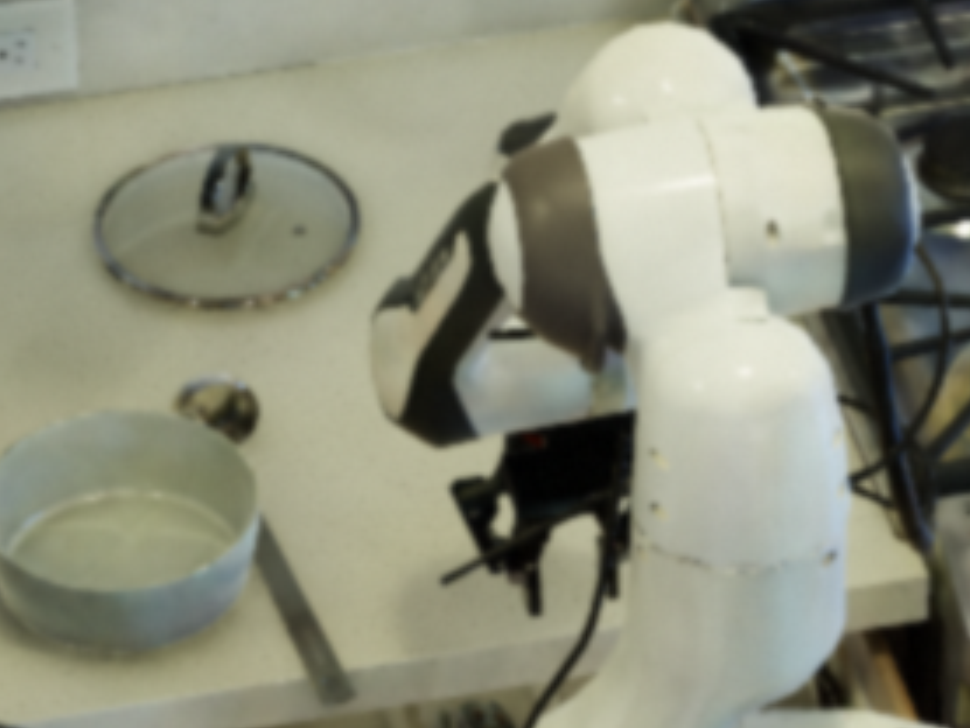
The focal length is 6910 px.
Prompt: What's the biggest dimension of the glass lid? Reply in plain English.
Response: Approximately 18 centimetres.

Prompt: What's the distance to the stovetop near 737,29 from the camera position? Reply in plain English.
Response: Depth: 473 centimetres.

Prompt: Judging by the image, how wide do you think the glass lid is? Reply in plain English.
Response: My estimate is 12 centimetres.

